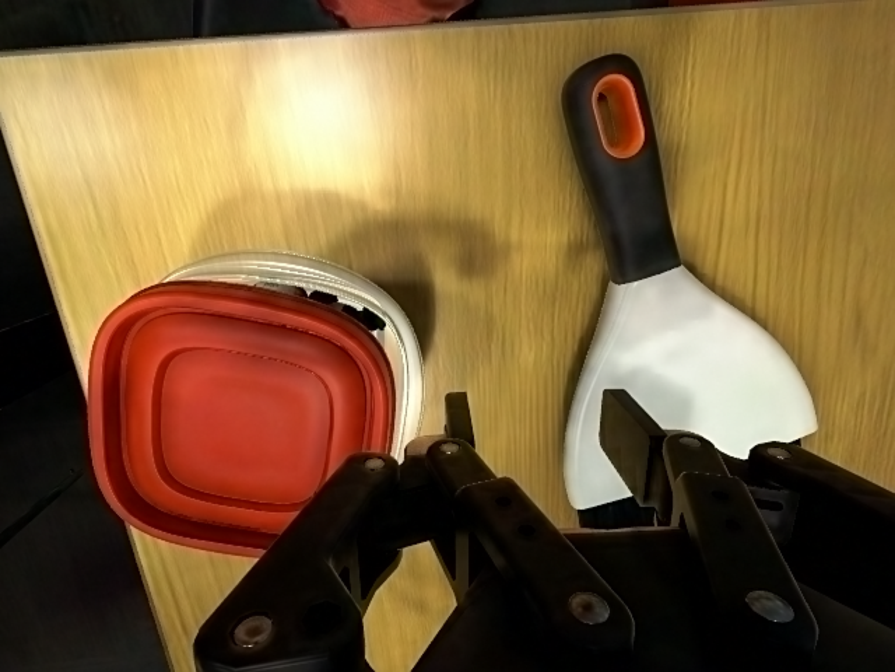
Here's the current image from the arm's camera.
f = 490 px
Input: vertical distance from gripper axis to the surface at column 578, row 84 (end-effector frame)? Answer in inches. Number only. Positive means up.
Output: 4.8
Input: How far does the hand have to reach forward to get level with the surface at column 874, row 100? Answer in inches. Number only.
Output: 4.4
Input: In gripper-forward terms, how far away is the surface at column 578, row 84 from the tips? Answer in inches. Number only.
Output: 3.4
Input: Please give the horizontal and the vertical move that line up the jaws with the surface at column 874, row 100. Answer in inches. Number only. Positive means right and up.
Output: (7.7, 4.7)
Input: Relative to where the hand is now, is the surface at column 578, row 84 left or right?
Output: right
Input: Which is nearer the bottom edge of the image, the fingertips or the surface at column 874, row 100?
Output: the fingertips
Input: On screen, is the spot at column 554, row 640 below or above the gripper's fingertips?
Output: below
